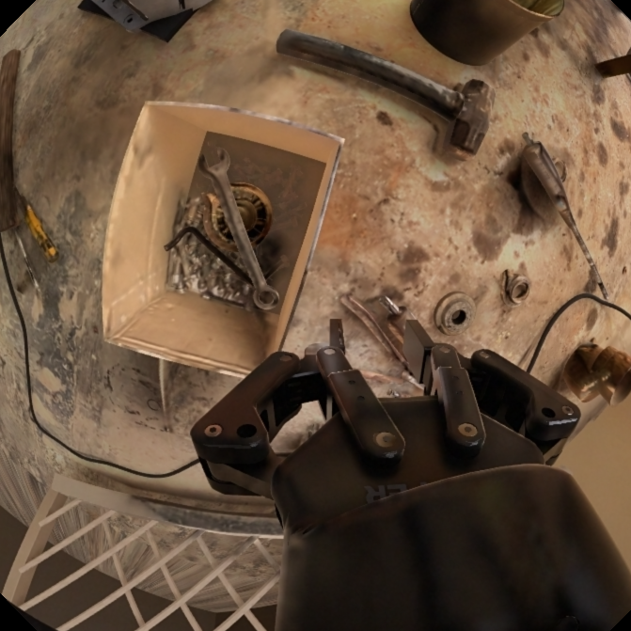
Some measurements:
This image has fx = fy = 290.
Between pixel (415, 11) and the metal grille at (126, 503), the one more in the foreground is pixel (415, 11).
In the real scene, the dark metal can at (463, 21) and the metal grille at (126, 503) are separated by 81.1 cm, point to point.
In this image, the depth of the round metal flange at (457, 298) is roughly 32.4 cm.
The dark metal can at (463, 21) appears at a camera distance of 14.3 cm.
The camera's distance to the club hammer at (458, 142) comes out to 22.8 cm.
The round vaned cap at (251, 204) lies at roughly 25.5 cm from the camera.
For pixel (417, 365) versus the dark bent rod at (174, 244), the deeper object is the dark bent rod at (174, 244).
